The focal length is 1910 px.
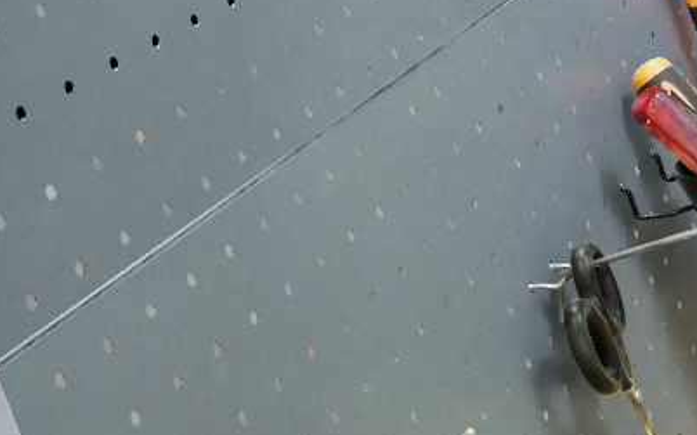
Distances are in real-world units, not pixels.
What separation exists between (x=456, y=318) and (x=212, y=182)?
164mm

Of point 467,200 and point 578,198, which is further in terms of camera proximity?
point 578,198

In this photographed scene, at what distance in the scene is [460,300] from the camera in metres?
0.778

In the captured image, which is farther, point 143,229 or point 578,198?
point 578,198

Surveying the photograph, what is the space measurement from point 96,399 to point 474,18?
318 millimetres

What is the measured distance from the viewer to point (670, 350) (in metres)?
0.955

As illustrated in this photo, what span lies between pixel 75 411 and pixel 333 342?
0.145 meters

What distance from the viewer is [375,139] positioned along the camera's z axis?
2.435 feet

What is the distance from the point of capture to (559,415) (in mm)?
837

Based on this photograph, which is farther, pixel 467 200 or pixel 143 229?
pixel 467 200

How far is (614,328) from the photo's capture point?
32.89 inches

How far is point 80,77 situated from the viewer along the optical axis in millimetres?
595

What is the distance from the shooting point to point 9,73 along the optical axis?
568mm

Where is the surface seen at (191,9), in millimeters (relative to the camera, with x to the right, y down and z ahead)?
(-53, -71, 651)

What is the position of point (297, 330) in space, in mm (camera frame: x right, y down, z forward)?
(-18, 39, 675)

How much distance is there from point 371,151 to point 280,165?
0.065m

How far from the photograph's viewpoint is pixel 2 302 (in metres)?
0.550
